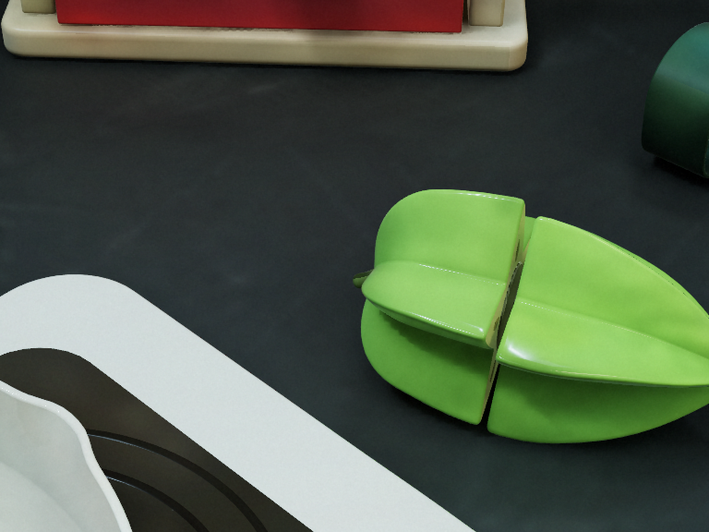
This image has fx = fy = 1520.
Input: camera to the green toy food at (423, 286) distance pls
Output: 31.0 cm.
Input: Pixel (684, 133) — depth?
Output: 38.2 cm.
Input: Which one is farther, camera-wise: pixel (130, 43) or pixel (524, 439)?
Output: Pixel (130, 43).
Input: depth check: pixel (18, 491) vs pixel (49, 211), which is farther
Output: Pixel (49, 211).
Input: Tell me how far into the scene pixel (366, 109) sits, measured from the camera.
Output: 42.0 cm.
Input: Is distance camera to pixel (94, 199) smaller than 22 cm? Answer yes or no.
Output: No.
